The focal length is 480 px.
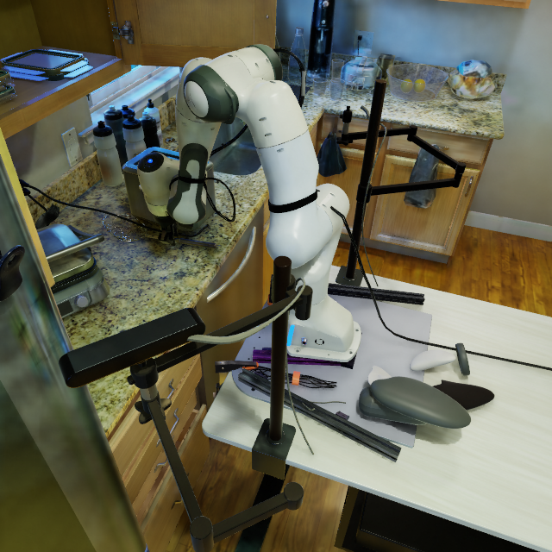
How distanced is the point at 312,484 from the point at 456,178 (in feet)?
4.162

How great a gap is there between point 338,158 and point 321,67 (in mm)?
604

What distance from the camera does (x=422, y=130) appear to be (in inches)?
95.72

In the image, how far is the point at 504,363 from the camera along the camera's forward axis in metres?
1.233

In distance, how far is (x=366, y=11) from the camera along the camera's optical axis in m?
2.698

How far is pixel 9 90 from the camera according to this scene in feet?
3.637

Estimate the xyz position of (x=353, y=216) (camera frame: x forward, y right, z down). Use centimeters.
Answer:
(288.6, 46.7, -35.8)

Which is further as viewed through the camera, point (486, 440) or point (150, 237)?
point (150, 237)

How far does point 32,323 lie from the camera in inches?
21.40

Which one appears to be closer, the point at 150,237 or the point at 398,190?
the point at 398,190

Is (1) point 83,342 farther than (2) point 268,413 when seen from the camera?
Yes

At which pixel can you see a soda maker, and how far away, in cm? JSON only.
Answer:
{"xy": [318, 46], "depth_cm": 270.2}

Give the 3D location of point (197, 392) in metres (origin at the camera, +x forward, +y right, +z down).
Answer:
(1.698, -0.278, 0.413)

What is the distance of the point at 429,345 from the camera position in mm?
1230

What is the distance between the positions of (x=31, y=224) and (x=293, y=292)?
0.374 m

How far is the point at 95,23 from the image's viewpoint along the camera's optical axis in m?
1.344

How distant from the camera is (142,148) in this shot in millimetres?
1789

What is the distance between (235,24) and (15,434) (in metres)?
1.148
